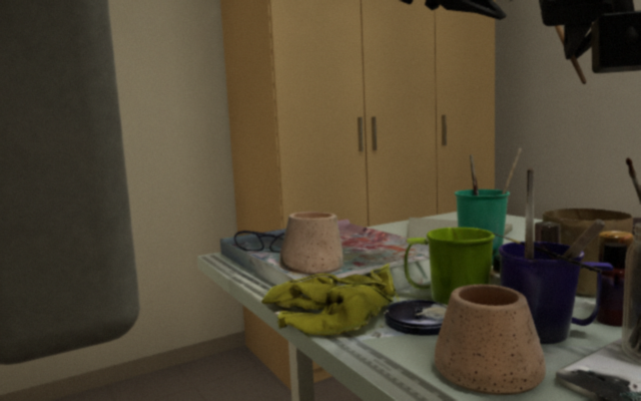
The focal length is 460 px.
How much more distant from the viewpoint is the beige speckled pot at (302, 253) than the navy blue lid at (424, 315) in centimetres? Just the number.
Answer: 18.2
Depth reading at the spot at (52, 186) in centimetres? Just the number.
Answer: 26.6
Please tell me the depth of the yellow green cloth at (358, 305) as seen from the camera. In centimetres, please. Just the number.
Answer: 54.6
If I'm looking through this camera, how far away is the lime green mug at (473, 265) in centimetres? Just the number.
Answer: 59.2
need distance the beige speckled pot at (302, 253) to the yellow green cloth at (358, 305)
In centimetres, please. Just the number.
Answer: 21.5
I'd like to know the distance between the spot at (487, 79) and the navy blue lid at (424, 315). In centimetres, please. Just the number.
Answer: 197.3
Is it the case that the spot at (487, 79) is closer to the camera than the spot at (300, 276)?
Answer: no
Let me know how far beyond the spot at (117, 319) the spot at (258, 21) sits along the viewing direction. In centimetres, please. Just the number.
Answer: 147.2
